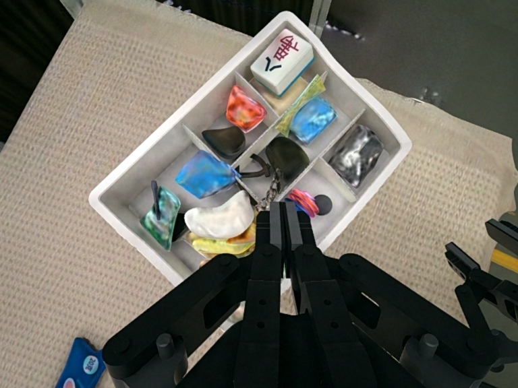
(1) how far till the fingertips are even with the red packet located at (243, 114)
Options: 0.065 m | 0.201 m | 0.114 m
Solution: 0.114 m
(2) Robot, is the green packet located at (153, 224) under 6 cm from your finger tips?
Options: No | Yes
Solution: No
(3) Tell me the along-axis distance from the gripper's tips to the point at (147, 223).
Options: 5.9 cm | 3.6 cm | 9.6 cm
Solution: 5.9 cm
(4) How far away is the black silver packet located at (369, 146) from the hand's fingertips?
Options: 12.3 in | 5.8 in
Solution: 5.8 in
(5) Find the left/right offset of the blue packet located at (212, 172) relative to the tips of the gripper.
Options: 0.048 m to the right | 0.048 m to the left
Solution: 0.048 m to the left
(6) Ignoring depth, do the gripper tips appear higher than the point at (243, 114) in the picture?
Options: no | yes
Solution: no
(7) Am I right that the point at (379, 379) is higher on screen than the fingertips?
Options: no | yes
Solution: no
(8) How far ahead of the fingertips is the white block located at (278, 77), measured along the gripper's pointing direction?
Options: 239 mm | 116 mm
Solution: 116 mm
